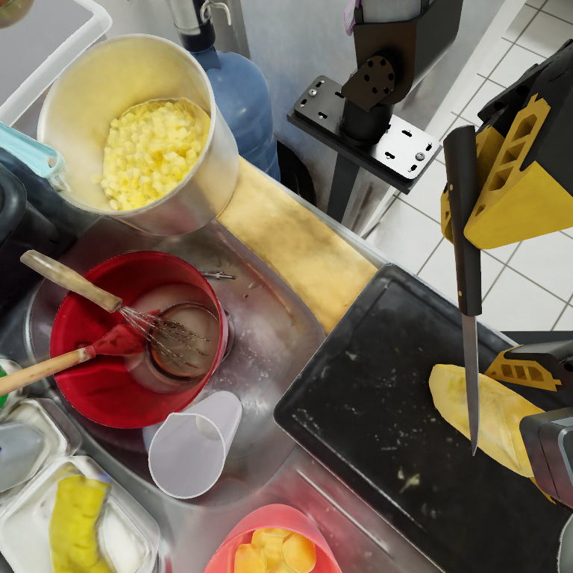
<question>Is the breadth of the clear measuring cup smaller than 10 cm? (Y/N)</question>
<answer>Y</answer>
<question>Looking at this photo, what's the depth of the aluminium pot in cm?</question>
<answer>32.0 cm from the camera.</answer>
